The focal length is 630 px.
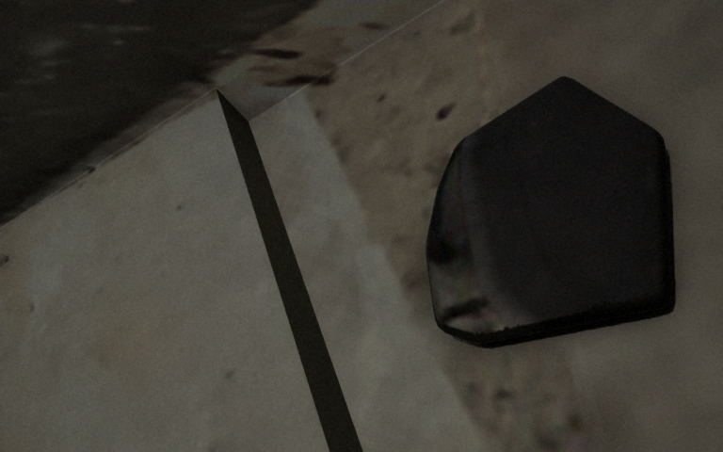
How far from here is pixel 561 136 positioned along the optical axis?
234 millimetres

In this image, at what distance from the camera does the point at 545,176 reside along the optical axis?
22.9cm

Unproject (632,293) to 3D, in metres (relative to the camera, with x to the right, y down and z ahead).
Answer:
(0.087, 0.022, 0.202)

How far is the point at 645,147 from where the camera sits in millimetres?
221

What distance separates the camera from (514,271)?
218mm

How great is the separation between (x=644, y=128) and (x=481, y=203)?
0.207ft

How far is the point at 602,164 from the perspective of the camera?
0.22m

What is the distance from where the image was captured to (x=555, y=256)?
0.701 feet

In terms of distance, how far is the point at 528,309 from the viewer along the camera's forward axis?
214mm

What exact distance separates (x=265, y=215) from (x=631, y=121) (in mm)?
157

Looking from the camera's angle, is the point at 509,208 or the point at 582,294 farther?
the point at 509,208

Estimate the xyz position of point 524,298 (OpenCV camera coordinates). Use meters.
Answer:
(0.055, 0.024, 0.215)

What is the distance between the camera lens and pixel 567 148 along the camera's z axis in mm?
230

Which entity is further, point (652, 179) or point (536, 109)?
point (536, 109)

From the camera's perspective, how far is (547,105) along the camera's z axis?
24.3 cm

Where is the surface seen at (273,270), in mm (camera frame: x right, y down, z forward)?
(-36, 18, 258)

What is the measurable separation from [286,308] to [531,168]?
107 mm

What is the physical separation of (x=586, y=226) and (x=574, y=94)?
5.9 centimetres

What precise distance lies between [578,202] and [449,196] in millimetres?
50

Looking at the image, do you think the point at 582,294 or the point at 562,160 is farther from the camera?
the point at 562,160

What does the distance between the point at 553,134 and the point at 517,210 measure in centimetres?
3.3
